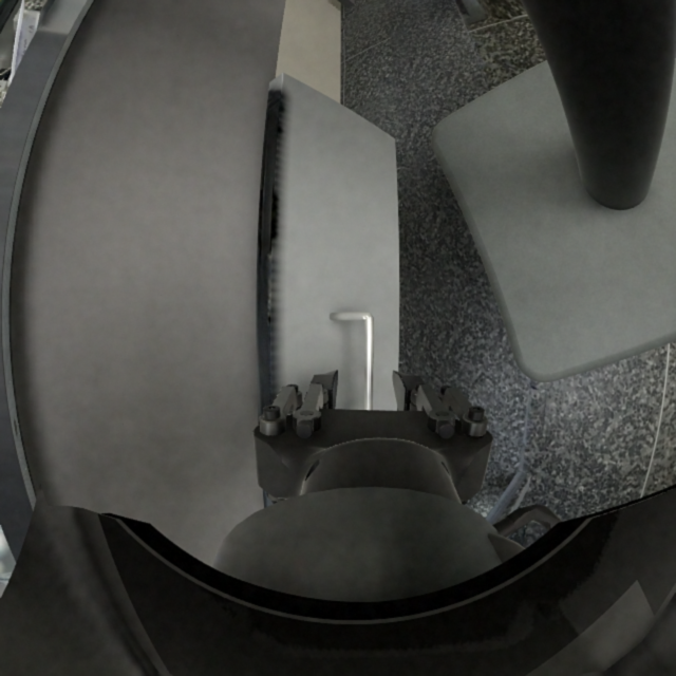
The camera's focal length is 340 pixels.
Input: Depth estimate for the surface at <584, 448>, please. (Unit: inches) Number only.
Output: 24.9
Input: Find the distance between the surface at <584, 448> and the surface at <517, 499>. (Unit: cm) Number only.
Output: 21.4
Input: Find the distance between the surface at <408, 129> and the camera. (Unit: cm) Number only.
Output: 92.4
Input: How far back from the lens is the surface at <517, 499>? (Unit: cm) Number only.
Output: 61.7
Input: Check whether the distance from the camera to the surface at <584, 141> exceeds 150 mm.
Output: yep
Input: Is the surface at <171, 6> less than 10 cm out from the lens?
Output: nope
